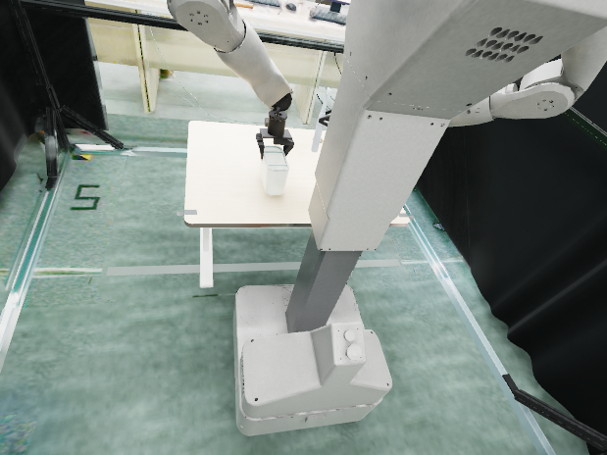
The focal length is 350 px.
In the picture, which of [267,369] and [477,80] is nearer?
[477,80]

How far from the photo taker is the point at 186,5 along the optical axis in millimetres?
654

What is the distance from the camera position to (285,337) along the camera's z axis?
1.080m

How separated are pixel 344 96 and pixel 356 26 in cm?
12.0

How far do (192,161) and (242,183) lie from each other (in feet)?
0.691

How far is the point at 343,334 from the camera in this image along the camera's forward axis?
0.877m

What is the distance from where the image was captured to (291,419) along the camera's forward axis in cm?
112.7

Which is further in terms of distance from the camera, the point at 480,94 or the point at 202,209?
the point at 202,209

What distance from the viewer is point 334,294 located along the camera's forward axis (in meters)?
1.081

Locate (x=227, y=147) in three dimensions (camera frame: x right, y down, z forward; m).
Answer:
(-0.304, -0.317, 1.378)

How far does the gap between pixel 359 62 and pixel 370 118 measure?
101mm

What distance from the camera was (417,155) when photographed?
69.5 cm

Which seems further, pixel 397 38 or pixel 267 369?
pixel 267 369

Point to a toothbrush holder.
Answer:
(272, 181)

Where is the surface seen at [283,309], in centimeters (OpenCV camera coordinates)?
(-7.8, 32.4, 136.2)

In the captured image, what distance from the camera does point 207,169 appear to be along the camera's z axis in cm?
126.3

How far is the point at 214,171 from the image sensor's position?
1.263 meters

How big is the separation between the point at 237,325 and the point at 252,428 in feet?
1.115
